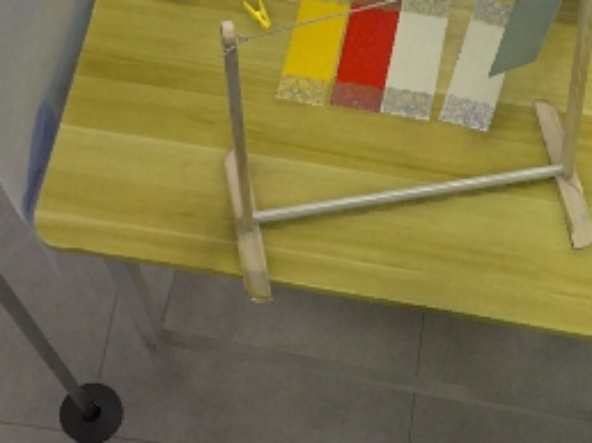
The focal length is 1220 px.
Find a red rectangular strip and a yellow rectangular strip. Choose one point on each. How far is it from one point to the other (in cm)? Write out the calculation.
Red rectangular strip: at (368, 65), depth ≈ 169.9 cm
Yellow rectangular strip: at (322, 40), depth ≈ 171.5 cm
Difference in the image plane ≈ 7.5 cm
Depth difference = 171.5 − 169.9 = 1.6 cm
Straight-line distance = √(difference in the image plane² + depth difference²) = √(7.5² + 1.6²) = 7.7 cm
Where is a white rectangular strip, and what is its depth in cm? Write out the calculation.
Pixel: (416, 70)
Opposite edges: (392, 49), (440, 57)
Span in pixels = √((440 − 392)² + (57 − 49)²) = 49 px
Physical span ≈ 6.8 cm
Depth = focal length × physical span ÷ span in pixels = 1220 × 6.8 ÷ 49 = 169.3 cm
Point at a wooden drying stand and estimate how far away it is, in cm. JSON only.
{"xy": [255, 262], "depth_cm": 159.0}
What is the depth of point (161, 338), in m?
2.167
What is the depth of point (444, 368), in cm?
232.1
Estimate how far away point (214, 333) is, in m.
2.354
